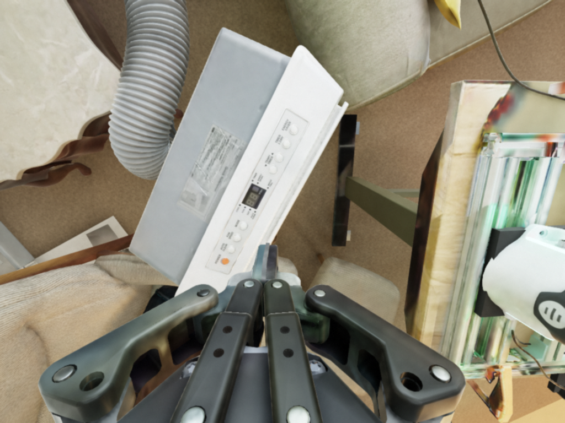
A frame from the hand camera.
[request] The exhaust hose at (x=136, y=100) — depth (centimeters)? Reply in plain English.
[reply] That's 56.0 centimeters.
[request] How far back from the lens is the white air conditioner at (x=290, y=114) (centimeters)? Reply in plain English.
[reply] Its depth is about 42.8 centimeters.
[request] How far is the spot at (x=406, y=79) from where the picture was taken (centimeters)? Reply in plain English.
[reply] 55.8 centimeters from the camera.
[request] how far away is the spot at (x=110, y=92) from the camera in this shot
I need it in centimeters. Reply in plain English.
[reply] I'd say 62.8 centimeters.
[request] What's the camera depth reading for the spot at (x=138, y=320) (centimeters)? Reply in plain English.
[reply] Roughly 9.8 centimeters.
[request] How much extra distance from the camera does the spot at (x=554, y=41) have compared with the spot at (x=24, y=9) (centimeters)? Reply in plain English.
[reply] 66.0 centimeters behind.
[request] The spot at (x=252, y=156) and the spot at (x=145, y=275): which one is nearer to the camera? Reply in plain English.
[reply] The spot at (x=252, y=156) is nearer the lens.
